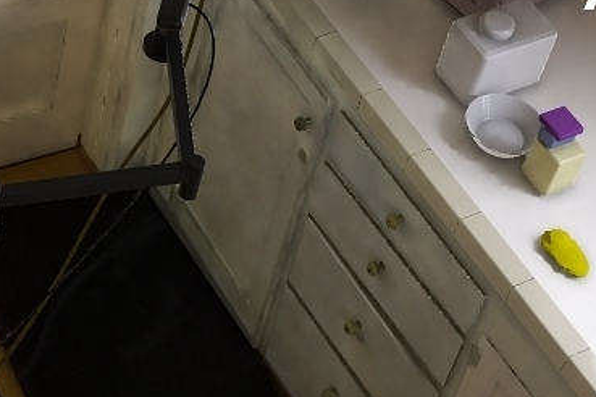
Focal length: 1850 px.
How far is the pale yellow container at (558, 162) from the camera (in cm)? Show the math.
Actual size ≈ 8.9 cm
Edge pixels: (528, 153), (576, 176)
Apparent size = √((576 − 528)² + (176 − 153)²) = 53 px
Depth = focal length × actual size ÷ apparent size = 1850 × 8.9 ÷ 53 = 310.7 cm
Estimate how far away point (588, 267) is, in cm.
304.9
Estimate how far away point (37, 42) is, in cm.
396.0
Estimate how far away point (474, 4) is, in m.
3.350
